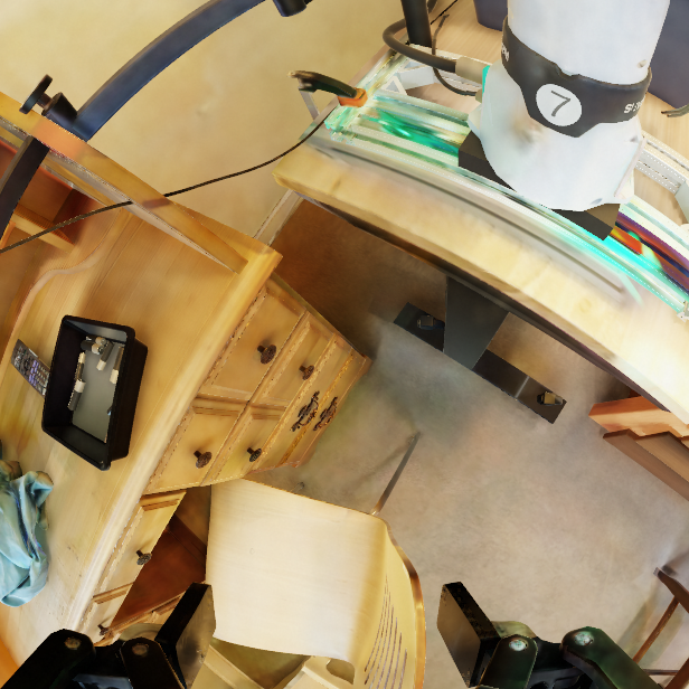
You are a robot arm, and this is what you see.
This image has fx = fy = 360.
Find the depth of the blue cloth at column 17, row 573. Somewhere near 12.5 inches.
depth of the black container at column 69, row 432 Estimated at 15.2 inches.
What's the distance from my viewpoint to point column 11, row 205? Its depth is about 7.6 inches.
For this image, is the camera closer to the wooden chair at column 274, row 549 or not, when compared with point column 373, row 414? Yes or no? yes
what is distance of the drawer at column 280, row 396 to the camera The depth is 24.7 inches.
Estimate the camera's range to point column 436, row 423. It's 41.1 inches away.
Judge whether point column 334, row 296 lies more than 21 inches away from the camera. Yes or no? yes
